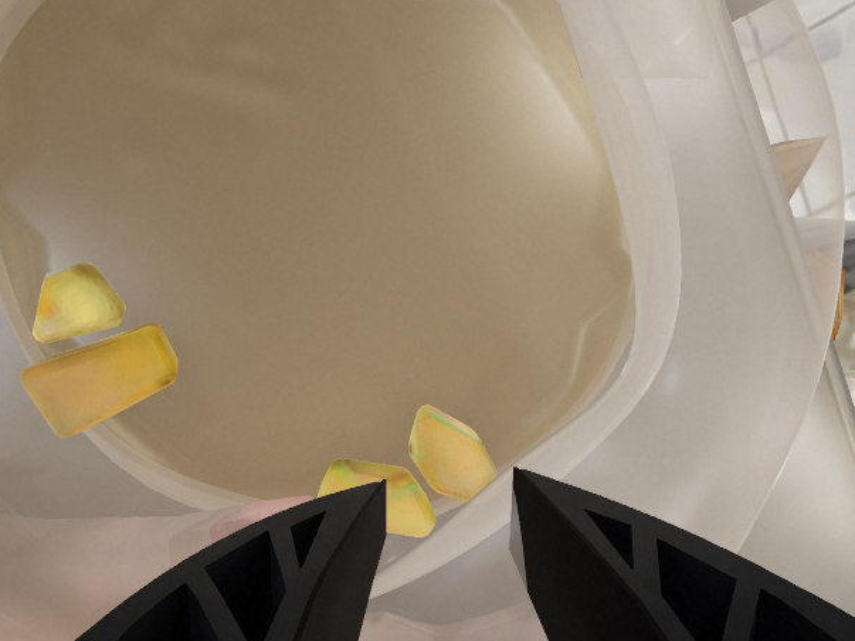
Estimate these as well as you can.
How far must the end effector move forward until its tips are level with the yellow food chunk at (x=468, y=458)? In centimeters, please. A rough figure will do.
3 cm

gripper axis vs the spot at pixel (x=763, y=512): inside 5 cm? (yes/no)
No

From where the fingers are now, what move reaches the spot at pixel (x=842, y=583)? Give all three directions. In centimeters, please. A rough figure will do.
12 cm to the right, then 6 cm down, then 6 cm forward

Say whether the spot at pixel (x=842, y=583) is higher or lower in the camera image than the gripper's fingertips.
Lower

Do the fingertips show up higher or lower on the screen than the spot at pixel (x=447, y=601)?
Higher

